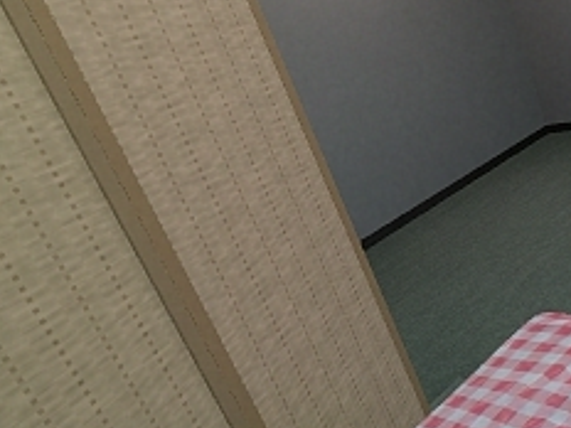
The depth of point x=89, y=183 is 111 centimeters.
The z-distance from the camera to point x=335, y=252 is 151 centimeters.
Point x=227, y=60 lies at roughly 137 centimeters from the camera.
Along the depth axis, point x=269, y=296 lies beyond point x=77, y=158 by 22 centimeters.
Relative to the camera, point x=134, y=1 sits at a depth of 123 centimeters.
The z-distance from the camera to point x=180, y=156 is 124 centimeters.
